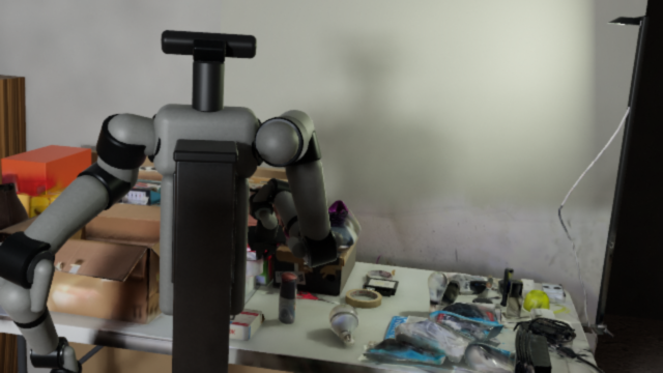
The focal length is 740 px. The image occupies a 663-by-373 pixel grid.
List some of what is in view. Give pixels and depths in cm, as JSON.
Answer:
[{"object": "black power strip", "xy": [530, 362], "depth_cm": 159.9}]

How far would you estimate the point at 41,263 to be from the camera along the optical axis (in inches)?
51.12

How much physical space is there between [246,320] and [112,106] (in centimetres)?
121.4

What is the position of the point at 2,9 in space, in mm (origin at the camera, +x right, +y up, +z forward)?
(-1167, 627, 2644)

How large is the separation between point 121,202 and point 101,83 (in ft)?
2.048

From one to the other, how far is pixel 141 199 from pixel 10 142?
751mm

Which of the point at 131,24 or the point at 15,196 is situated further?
the point at 131,24

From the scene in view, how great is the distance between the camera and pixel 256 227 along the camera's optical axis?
1946mm

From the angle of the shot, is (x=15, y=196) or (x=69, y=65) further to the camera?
(x=69, y=65)

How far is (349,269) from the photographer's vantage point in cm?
220.9

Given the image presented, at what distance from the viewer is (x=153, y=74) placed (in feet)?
8.499

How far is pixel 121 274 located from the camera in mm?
1684

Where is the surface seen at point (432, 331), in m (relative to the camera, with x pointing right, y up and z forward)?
(0.229, -0.328, 1.691)

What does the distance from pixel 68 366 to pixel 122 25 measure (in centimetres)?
141.8

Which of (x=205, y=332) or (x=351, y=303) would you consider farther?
(x=351, y=303)

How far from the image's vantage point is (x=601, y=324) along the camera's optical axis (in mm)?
2069

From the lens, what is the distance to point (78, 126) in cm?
268.3

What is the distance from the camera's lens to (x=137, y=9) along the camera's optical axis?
255.4 cm
